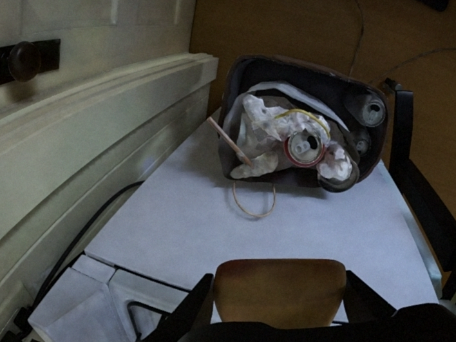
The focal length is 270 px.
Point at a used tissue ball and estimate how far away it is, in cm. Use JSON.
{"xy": [339, 160], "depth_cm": 43.8}
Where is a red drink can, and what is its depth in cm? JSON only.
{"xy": [301, 149], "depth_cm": 39.9}
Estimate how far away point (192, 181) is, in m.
0.516
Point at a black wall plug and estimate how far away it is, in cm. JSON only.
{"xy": [12, 341], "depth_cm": 19.5}
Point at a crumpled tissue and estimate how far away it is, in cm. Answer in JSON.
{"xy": [245, 171], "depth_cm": 45.3}
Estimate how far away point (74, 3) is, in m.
0.356
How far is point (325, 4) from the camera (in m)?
0.855
